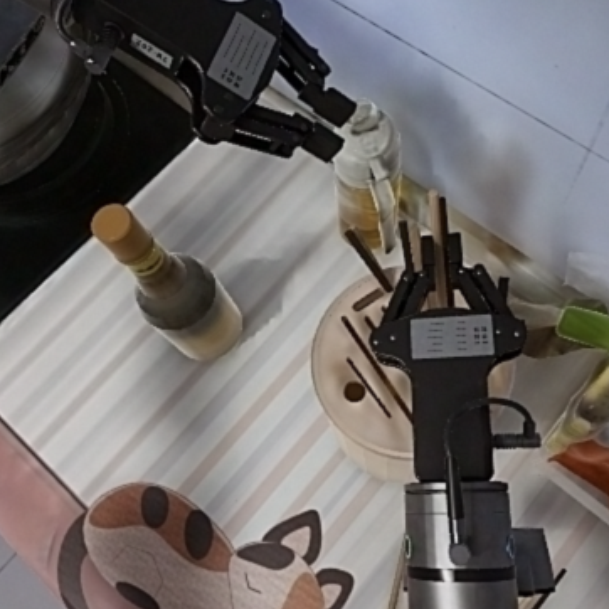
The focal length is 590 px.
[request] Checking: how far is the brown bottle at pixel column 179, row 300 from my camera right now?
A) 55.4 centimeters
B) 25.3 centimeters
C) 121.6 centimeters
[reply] A
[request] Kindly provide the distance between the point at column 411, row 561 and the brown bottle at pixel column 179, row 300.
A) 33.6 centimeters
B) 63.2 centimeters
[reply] A
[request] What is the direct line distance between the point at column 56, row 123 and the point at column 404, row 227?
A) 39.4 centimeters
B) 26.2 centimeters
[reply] A
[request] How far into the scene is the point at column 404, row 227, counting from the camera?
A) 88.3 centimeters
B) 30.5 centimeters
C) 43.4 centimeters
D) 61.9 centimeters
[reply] C
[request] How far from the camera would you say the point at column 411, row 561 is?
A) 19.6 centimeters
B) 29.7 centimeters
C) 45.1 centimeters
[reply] B
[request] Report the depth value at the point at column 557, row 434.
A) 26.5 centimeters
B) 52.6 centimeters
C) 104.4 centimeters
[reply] B
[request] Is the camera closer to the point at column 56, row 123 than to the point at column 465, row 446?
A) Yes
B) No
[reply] B
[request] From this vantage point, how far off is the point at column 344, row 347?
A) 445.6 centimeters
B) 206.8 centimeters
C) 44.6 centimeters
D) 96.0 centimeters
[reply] C
